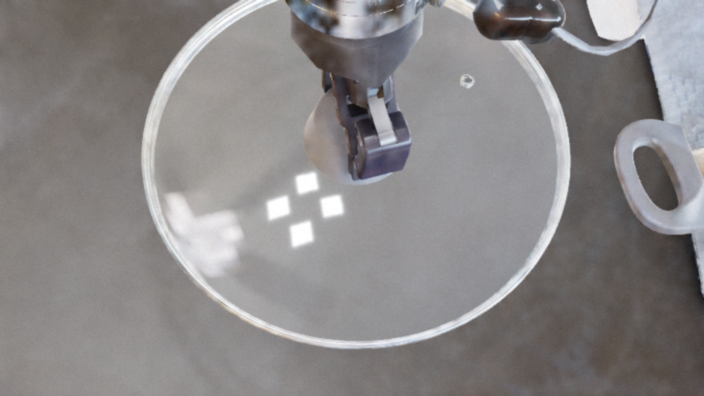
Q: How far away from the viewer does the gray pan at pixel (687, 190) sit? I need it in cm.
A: 144 cm
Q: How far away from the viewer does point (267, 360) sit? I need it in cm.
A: 147 cm
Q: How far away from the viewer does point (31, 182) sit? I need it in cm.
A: 153 cm
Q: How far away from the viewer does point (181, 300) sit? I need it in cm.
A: 149 cm
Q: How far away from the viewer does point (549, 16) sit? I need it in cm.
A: 124 cm
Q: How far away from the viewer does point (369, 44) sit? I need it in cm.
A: 125 cm
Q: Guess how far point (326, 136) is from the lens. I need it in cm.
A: 139 cm
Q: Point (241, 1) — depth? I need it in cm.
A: 149 cm
